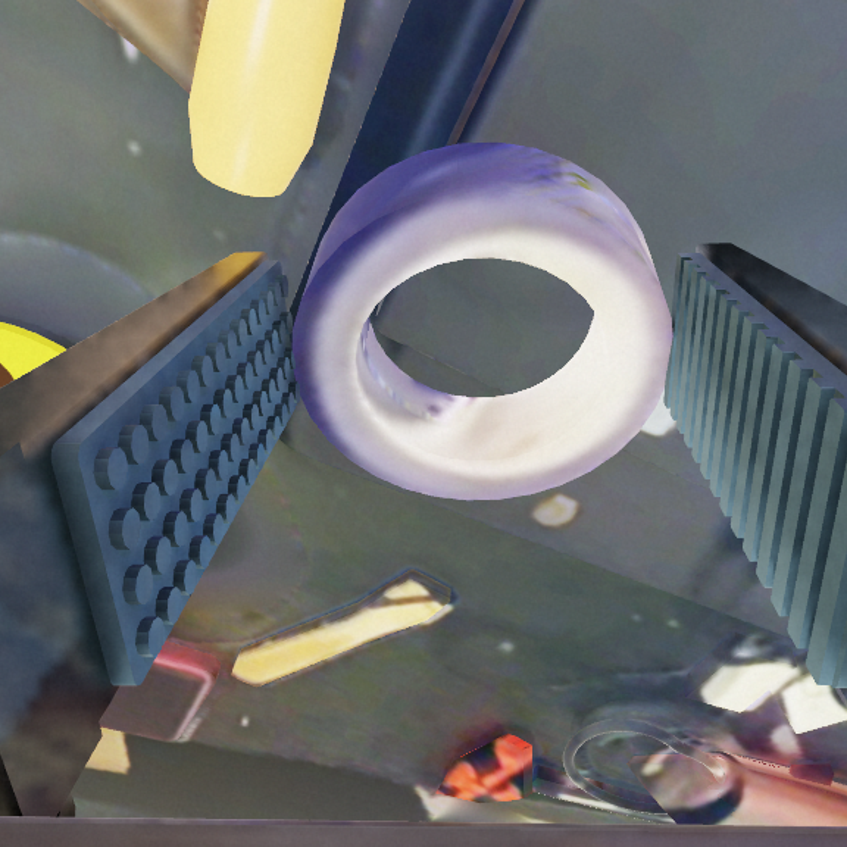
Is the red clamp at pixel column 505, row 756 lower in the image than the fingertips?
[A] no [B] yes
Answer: B
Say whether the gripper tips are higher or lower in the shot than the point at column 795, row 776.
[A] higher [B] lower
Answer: A
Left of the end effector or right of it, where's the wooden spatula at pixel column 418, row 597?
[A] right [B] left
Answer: B
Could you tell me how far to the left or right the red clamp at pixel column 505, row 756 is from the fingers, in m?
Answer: 0.014 m to the right
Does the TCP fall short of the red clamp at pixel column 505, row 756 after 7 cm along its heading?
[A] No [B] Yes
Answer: B
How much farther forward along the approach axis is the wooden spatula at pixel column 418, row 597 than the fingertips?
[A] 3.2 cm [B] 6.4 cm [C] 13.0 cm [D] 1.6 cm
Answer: C
